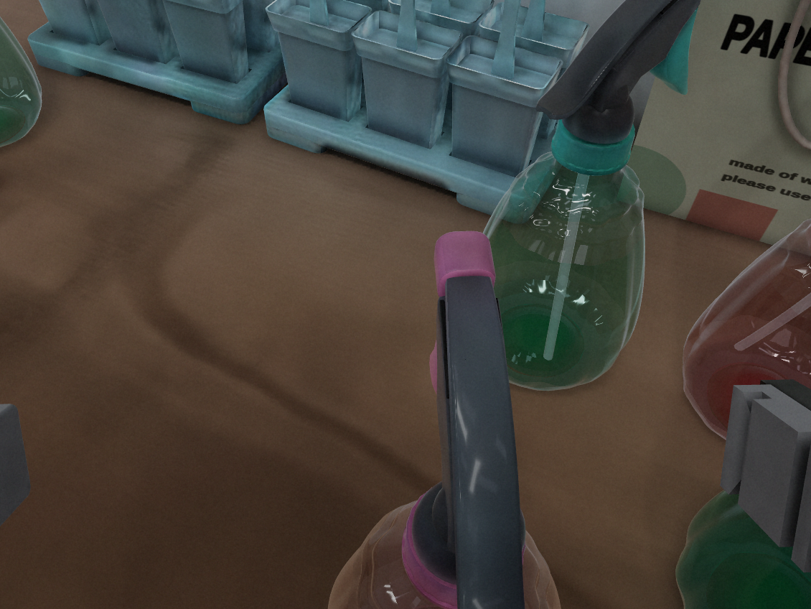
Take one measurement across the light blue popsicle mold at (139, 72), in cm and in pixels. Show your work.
Physical span ≈ 20.3 cm
Edges: (38, 64), (284, 84)
Span in pixels = sqrt((284 - 38)^2 + (84 - 64)^2) = 247 px
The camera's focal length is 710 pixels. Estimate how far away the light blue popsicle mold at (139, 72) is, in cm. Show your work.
Depth = focal length * physical span / span in pixels = 710 * 20.3 / 247 = 58.4 cm
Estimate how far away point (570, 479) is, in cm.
34.2
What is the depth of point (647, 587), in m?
0.310
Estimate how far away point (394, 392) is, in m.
0.374
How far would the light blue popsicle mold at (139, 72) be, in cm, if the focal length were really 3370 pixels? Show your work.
Depth = focal length * physical span / span in pixels = 3370 * 20.3 / 247 = 277.0 cm
